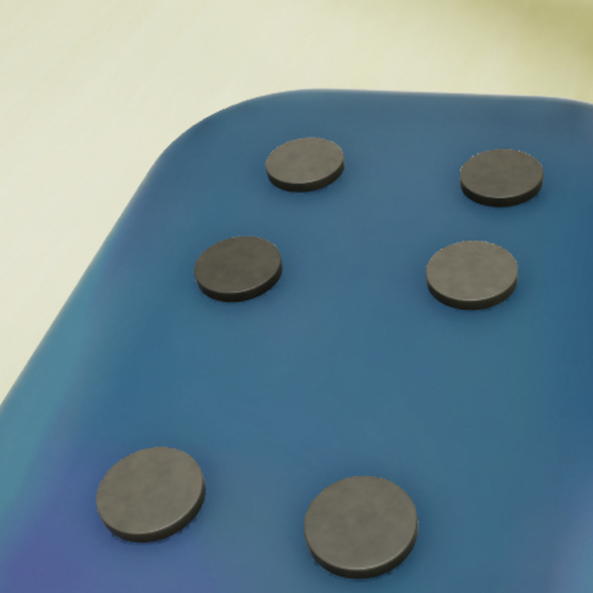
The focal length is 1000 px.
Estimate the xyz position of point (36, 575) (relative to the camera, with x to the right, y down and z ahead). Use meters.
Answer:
(-0.044, 0.048, 0.171)

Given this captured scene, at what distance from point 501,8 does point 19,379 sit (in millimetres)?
318

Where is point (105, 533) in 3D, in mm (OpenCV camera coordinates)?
(-33, 42, 175)

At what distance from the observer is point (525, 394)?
0.184 m

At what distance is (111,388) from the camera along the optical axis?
202 mm

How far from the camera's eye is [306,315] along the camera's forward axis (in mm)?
209

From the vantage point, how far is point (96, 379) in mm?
204

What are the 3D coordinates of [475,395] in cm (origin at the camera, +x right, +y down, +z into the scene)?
(3.4, 1.9, 18.6)

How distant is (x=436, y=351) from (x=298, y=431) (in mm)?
32

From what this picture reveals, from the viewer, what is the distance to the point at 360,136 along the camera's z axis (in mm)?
256

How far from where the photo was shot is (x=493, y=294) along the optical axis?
0.201 metres

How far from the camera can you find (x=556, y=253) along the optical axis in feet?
0.696

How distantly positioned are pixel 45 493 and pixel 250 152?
0.356 feet

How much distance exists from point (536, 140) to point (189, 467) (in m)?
0.122

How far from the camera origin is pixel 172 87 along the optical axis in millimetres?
439

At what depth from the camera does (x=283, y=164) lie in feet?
0.806
